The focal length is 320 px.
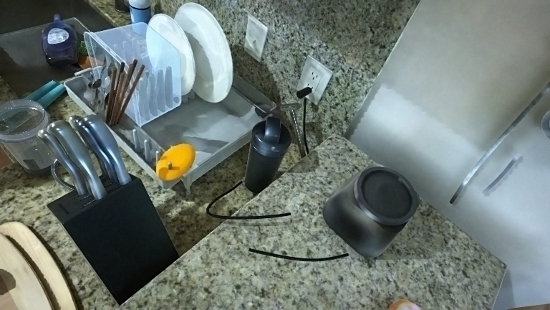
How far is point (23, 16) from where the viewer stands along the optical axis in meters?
1.211

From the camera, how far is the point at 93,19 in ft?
4.070

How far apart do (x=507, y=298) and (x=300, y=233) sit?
0.557 metres

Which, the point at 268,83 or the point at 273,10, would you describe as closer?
the point at 273,10

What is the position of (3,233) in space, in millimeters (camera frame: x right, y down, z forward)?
(-533, 154, 630)

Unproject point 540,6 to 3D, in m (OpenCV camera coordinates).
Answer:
(0.400, -0.223, 0.483)

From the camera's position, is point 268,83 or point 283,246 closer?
point 283,246

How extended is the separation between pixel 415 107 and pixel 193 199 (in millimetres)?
551

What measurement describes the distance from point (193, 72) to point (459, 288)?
78.7 centimetres

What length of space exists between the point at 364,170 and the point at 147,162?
49.4 cm

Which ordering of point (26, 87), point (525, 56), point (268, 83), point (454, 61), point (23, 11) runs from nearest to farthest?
1. point (525, 56)
2. point (454, 61)
3. point (268, 83)
4. point (26, 87)
5. point (23, 11)

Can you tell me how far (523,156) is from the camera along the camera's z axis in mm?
600

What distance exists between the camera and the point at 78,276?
2.055ft

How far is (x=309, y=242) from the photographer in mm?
649

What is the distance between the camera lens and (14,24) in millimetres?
1204

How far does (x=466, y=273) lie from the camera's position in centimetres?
68.6

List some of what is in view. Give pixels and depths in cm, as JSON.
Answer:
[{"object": "black bottle", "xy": [276, 144], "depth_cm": 67.6}, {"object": "knife", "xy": [84, 159], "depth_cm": 48.1}]

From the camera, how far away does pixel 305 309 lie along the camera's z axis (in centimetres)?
56.8
